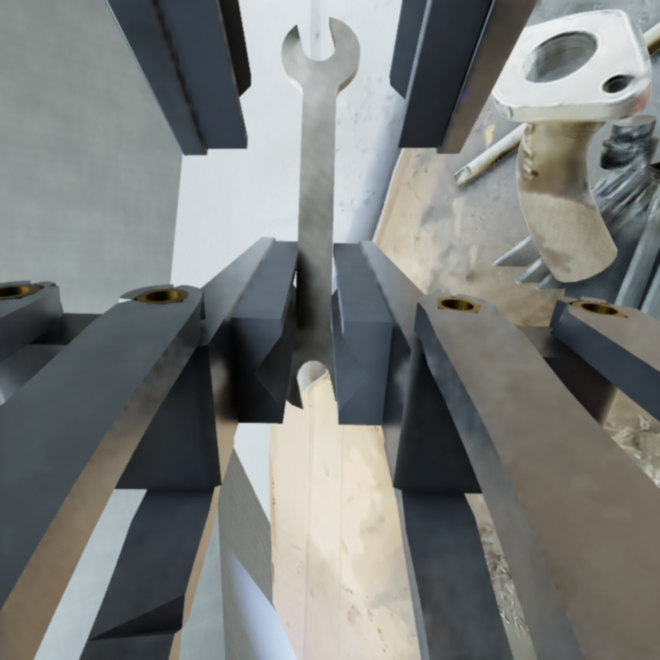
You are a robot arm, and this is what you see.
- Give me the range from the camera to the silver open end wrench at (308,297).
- It's about 10.5 centimetres away.
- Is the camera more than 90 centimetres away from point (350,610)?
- no
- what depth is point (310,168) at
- Depth: 10.9 centimetres.
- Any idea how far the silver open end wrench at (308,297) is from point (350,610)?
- I'd say 63.1 centimetres.
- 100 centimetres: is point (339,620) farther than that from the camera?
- no
